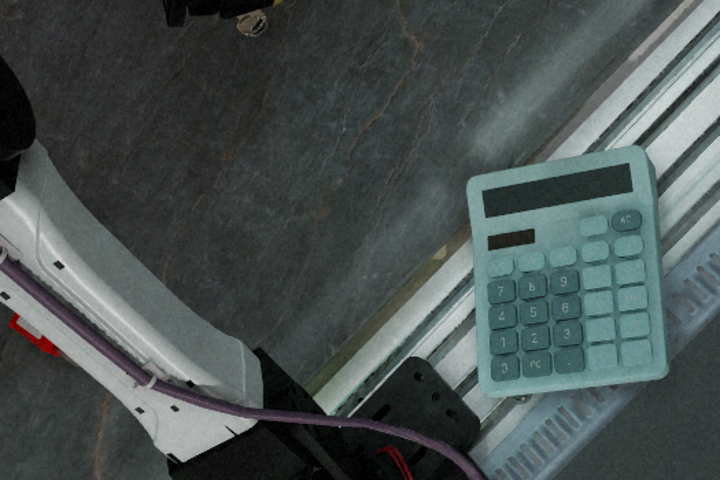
- width of the mint green calculator located at [562, 228] in scene: 0.120 metres
- the mint green calculator located at [562, 228] camera range: 0.767 metres
